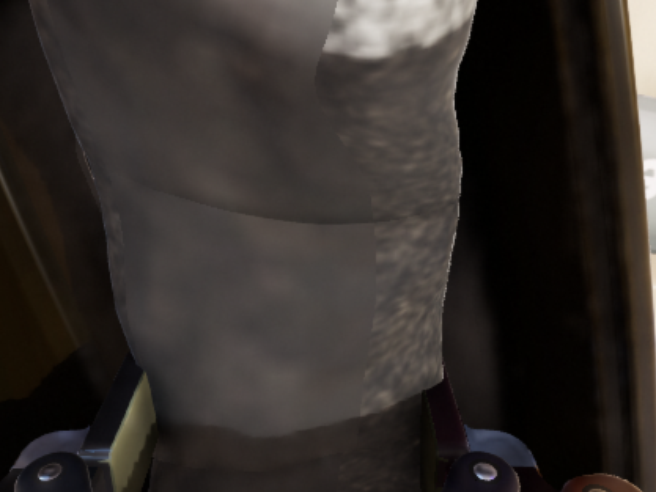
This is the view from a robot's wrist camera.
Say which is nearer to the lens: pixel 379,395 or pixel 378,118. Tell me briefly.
Pixel 378,118, it seems.

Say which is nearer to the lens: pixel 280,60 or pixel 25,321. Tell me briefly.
Pixel 280,60, it seems.

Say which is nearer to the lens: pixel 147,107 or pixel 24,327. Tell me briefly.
Pixel 147,107, it seems.

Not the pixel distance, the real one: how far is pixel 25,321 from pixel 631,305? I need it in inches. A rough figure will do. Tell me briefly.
My estimate is 5 inches.

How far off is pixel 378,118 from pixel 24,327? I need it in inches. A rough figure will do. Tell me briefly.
Approximately 4 inches.

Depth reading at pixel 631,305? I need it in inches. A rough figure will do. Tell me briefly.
4 inches or so.

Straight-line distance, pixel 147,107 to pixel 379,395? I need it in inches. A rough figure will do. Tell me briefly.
Around 3 inches, point to point.

